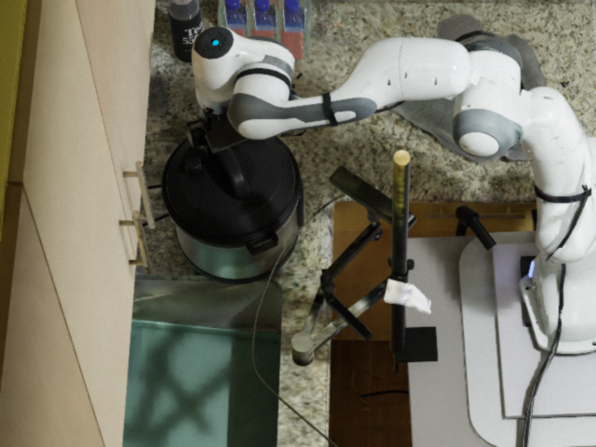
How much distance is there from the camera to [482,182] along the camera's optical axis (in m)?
4.18

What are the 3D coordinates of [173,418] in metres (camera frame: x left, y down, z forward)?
(0.253, 0.398, 4.134)

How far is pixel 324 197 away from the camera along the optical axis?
13.691ft

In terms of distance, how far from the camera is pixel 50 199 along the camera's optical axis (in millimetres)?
2576

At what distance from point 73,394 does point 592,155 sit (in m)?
1.30

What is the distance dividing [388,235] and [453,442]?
62.3 centimetres

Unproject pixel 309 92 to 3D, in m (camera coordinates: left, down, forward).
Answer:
(-0.025, -0.277, 4.295)

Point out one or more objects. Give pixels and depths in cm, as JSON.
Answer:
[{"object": "white strip", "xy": [396, 291], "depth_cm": 369.3}]

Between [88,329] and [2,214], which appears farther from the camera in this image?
[88,329]

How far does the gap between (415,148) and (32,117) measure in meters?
1.87

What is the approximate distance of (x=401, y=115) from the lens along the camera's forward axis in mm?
4244

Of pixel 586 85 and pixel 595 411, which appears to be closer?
pixel 595 411

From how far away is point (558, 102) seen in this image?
11.443 ft

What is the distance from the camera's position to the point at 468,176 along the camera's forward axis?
4.18 metres

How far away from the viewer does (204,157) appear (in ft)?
12.91

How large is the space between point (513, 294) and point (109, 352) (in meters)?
1.15

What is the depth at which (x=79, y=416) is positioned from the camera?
283.8 cm

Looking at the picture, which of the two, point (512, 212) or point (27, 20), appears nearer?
point (27, 20)
